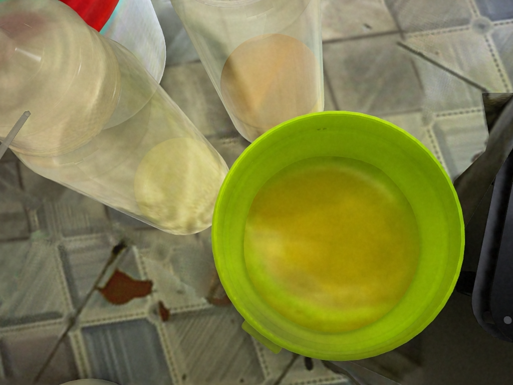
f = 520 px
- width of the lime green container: 12.7 centimeters.
